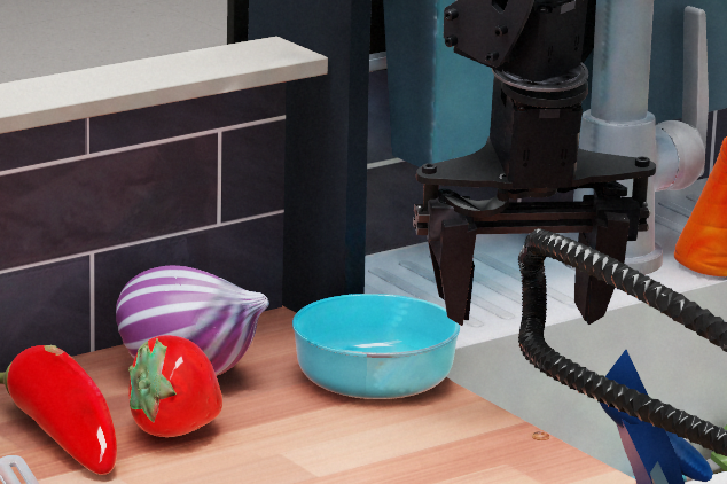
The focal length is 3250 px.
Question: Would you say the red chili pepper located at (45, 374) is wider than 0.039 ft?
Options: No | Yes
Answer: Yes

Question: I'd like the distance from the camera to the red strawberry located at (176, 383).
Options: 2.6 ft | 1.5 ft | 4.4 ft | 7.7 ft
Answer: 4.4 ft

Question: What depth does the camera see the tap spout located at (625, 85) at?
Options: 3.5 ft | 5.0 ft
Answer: 5.0 ft

